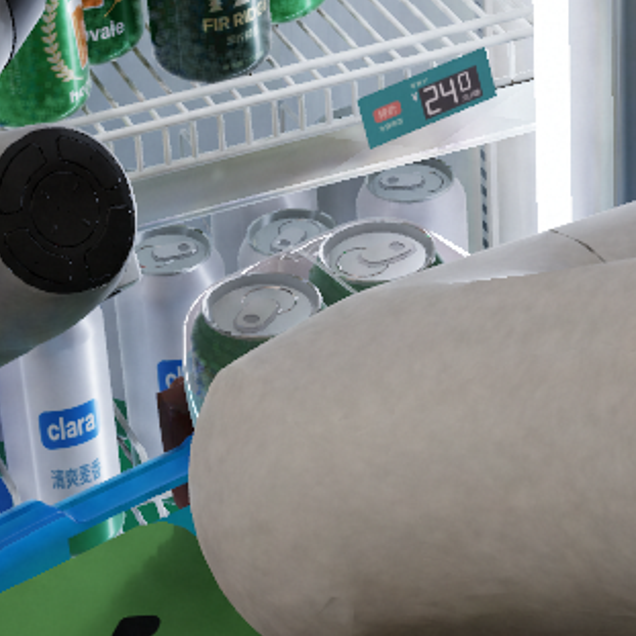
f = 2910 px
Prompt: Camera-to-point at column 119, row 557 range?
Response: Looks like 133.4 cm.

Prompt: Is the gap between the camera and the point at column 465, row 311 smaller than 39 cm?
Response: No.

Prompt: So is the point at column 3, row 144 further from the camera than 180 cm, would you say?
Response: No.

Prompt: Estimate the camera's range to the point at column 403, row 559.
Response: Around 80.0 cm.

